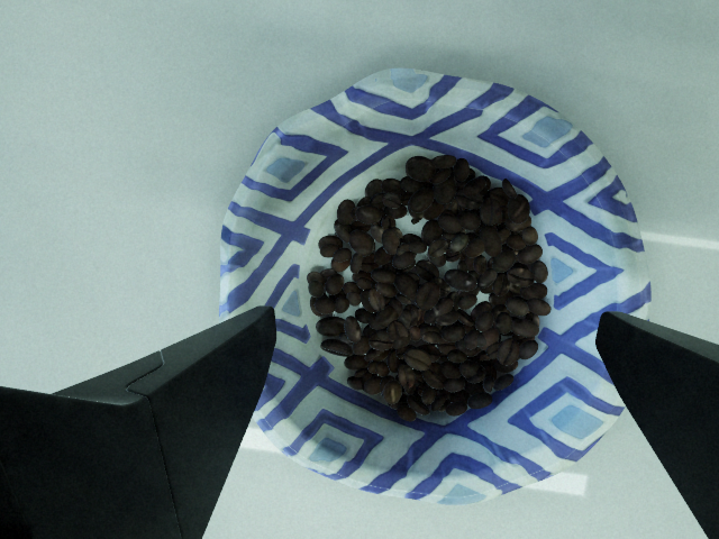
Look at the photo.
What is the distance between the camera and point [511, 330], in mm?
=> about 167 millimetres
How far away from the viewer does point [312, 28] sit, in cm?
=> about 16.9 centimetres
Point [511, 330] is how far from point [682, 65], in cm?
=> about 12.7 centimetres
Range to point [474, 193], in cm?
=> about 15.7 centimetres
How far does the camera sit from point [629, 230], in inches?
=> about 5.3 inches
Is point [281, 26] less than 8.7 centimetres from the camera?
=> no
